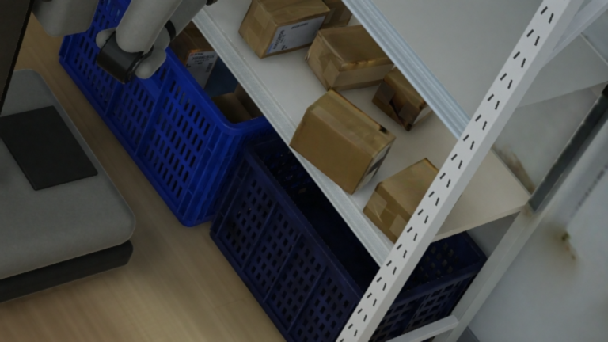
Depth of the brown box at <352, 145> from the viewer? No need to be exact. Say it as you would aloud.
Two hundred eighty-four centimetres.
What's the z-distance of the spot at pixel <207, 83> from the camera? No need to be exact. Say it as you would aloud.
Three hundred forty-four centimetres.
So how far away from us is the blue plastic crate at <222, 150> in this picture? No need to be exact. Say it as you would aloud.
Three hundred twenty-two centimetres.
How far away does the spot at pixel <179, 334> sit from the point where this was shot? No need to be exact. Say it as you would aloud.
Three hundred eighteen centimetres.
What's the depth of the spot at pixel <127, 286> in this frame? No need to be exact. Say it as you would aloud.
Three hundred twenty-one centimetres.
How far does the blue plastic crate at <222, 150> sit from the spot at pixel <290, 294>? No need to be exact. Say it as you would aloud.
Thirty-four centimetres.
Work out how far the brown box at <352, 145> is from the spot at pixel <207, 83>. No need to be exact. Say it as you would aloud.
Sixty-nine centimetres.
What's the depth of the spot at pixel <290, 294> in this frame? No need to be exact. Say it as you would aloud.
Three hundred twenty-two centimetres.
